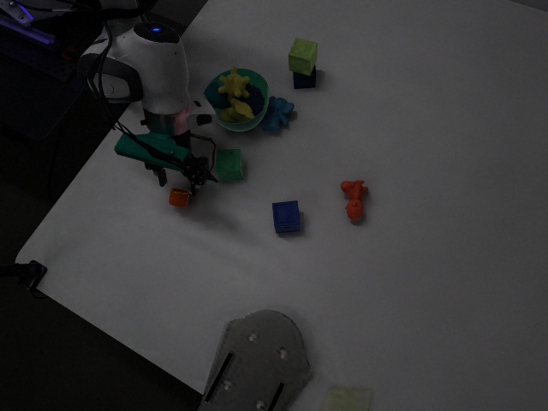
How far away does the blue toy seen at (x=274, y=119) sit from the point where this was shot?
35.0in.
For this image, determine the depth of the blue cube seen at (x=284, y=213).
31.1in.
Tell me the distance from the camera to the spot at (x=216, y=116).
28.6in.
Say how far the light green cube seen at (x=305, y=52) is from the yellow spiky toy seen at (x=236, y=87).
7.2in.
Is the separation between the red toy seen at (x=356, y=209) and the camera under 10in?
Nope.
